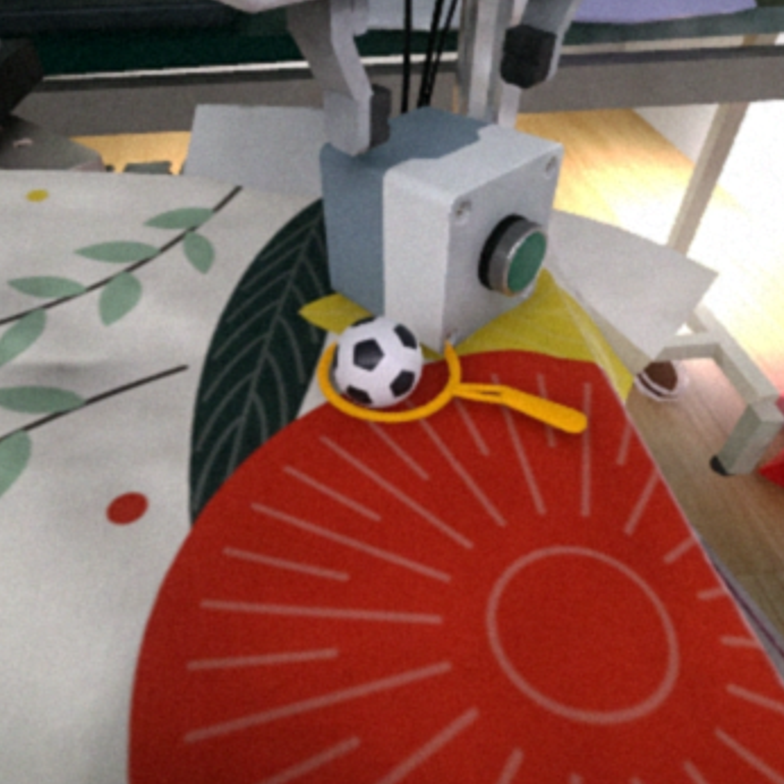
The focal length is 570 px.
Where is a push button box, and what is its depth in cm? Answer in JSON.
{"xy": [461, 236], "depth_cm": 20.7}
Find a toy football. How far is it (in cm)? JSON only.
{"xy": [390, 372], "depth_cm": 20.5}
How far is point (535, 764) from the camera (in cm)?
14.0
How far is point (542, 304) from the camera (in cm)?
27.1
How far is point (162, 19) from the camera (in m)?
0.608
